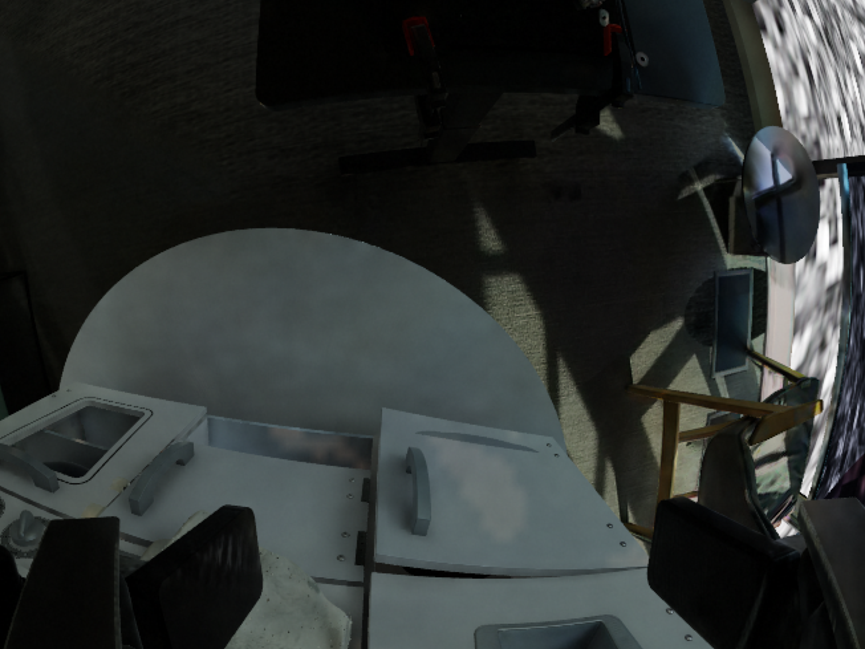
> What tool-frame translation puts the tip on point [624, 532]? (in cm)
right: 18.9 cm / down: 13.8 cm / forward: 27.8 cm
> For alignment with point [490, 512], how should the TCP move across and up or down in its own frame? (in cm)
right: 5.2 cm / down: 10.3 cm
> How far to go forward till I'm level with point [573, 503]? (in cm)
32.5 cm
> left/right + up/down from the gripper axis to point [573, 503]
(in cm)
right: 14.9 cm / down: 11.7 cm
